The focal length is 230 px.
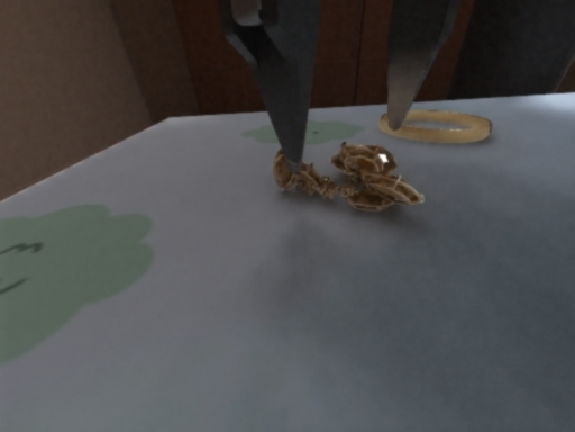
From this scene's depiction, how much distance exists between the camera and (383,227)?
70 mm

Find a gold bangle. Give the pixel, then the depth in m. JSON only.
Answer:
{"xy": [480, 123], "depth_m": 0.145}

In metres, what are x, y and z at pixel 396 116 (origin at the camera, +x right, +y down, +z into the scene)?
(0.050, -0.045, 0.103)

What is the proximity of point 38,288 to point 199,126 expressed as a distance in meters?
0.173

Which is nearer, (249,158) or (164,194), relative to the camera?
(164,194)

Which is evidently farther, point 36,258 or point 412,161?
point 412,161

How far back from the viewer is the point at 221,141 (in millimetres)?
158

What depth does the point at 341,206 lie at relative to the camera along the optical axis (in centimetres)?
8.1

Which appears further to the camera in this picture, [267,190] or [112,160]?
[112,160]

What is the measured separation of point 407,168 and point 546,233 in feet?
0.171

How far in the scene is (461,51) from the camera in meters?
0.339

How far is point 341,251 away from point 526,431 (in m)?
0.041

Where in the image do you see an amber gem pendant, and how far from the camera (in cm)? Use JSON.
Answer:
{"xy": [376, 167], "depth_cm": 7.4}

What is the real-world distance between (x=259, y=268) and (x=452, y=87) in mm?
455

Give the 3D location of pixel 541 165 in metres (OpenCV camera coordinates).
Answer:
(0.111, -0.022, 0.099)

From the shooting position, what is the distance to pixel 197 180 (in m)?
0.106

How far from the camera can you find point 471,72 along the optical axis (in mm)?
323

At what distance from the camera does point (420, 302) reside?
0.049 metres

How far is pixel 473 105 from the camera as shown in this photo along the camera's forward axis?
21.2cm
